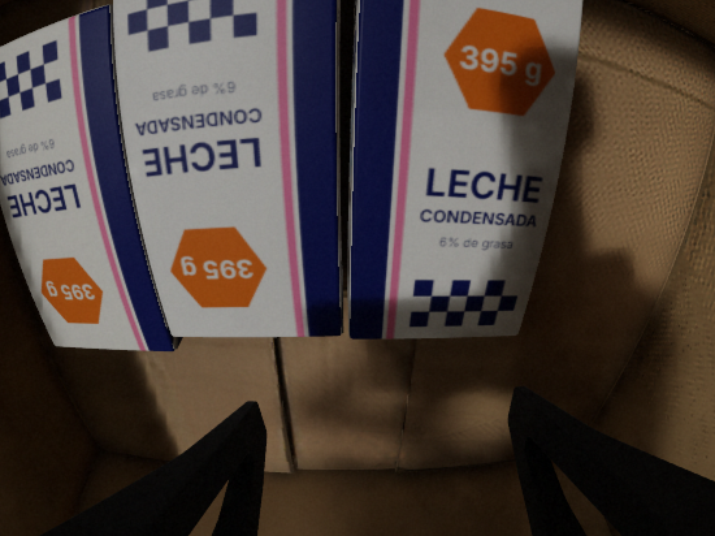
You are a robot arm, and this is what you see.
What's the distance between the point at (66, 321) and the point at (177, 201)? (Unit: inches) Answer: roughly 3.0 inches
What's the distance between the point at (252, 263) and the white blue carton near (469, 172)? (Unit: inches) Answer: roughly 2.7 inches
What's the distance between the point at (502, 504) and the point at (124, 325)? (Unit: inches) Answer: roughly 9.5 inches
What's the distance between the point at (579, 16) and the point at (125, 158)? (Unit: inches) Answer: roughly 5.2 inches
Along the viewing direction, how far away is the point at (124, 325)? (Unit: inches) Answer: roughly 4.9 inches
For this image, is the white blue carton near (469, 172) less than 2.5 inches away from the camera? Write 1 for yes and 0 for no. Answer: 0
